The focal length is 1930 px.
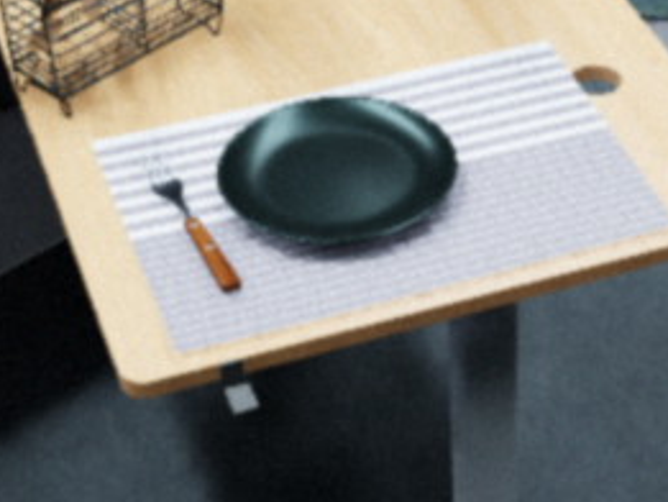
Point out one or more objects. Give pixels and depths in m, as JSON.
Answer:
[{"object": "dark round dish", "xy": [282, 170], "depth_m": 1.729}, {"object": "fork", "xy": [223, 272], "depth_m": 1.622}]

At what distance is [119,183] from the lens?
1.74 m

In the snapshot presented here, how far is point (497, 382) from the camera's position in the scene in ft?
5.73

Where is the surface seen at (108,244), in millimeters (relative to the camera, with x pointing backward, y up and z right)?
(-1679, 5, -192)

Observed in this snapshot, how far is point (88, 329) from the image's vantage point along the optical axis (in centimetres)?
242.7

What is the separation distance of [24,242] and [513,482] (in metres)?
0.76

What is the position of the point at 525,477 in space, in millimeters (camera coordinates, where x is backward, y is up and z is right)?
(-2312, -274, 231)

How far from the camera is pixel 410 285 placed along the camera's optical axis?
1.61 meters

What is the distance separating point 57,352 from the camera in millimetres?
2409

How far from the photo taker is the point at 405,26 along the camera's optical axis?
1914 mm

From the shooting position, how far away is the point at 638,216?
1661 mm

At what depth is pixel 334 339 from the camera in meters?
1.58

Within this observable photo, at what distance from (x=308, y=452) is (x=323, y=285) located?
2.576ft
